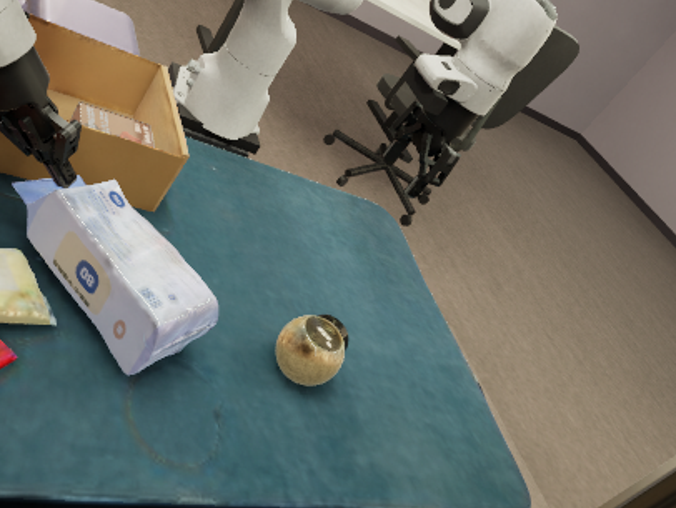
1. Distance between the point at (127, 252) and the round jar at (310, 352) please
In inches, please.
Around 10.6 inches.
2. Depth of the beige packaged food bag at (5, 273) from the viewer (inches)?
Around 29.3 inches.
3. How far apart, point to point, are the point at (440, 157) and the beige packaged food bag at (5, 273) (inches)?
Around 23.4 inches.
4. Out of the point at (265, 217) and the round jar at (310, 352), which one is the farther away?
The point at (265, 217).
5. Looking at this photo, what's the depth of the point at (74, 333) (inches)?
Around 30.6 inches.
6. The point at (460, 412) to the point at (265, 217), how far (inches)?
Around 17.9 inches.
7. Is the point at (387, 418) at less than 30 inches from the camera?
No.
